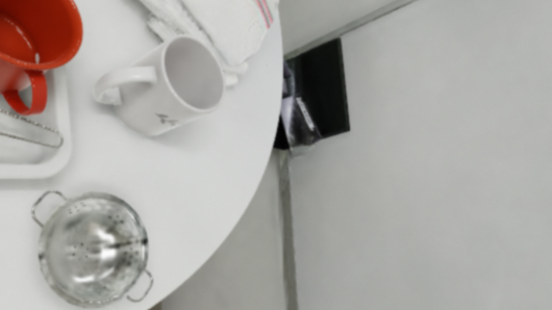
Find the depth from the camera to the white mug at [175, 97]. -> 17 inches, roughly.
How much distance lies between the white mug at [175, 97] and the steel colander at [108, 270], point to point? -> Straight line: 7 inches.
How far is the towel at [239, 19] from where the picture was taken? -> Looks like 22 inches.
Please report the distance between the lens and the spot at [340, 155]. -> Looks like 34 inches.
